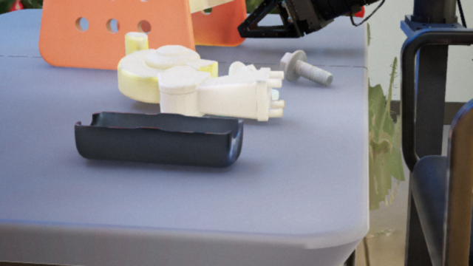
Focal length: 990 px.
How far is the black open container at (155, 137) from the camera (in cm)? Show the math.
True size ≈ 11.0 cm
Edges: (74, 132), (242, 144)
Apparent size = √((242 - 74)² + (144 - 132)²) = 168 px
Depth = focal length × true size / apparent size = 990 × 11.0 / 168 = 64.8 cm
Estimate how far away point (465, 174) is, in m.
0.821
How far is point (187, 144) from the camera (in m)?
0.634
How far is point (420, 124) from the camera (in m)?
1.497
